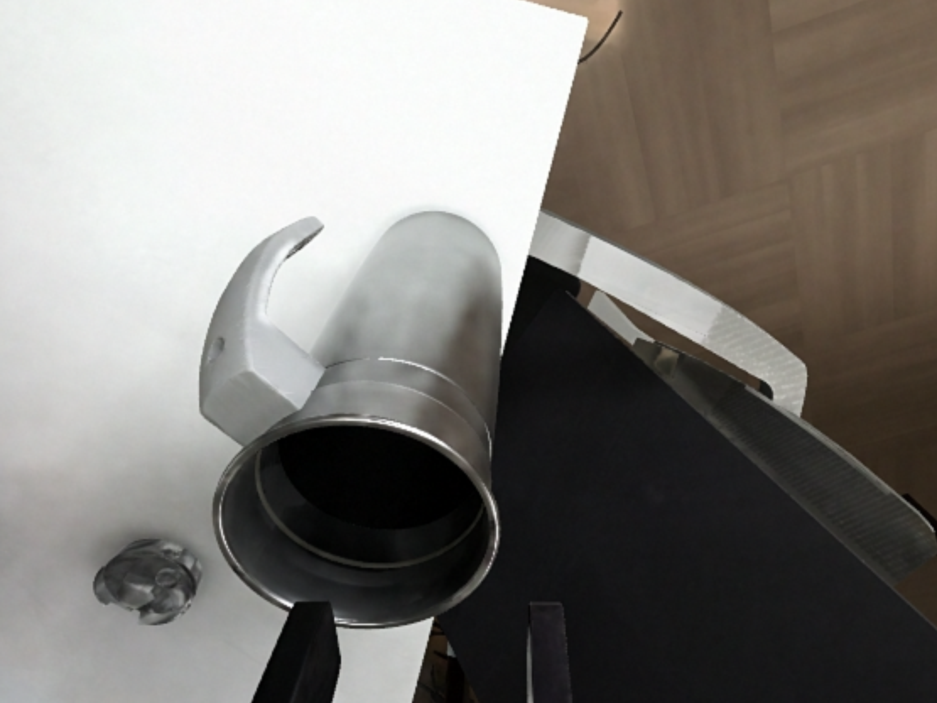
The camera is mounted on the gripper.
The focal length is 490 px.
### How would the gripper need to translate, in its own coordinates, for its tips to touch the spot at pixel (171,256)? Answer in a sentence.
Using the gripper's own axes, the move from the fingertips to the spot at pixel (171,256) is 22.0cm to the left, 0.0cm up and 25.9cm forward.

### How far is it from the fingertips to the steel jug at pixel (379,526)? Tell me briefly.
Measured from the fingertips, the steel jug is 9.4cm away.

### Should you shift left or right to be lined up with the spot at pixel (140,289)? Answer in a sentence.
The side of the gripper that the spot at pixel (140,289) is on is the left.

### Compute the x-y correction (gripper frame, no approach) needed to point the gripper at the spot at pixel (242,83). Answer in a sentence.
Along its own axes, the gripper should go toward the spot at pixel (242,83) by 14.8cm to the left and 11.2cm up.

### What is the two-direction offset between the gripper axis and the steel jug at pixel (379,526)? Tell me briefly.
Go 3.4cm to the left and 5.1cm down.

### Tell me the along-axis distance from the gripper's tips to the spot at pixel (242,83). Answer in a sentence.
The along-axis distance from the fingertips to the spot at pixel (242,83) works out to 26.2cm.

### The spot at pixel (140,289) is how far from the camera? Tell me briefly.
The spot at pixel (140,289) sits 35.4cm from the camera.

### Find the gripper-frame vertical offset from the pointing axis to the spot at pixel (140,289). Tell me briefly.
Move 2.5cm down.

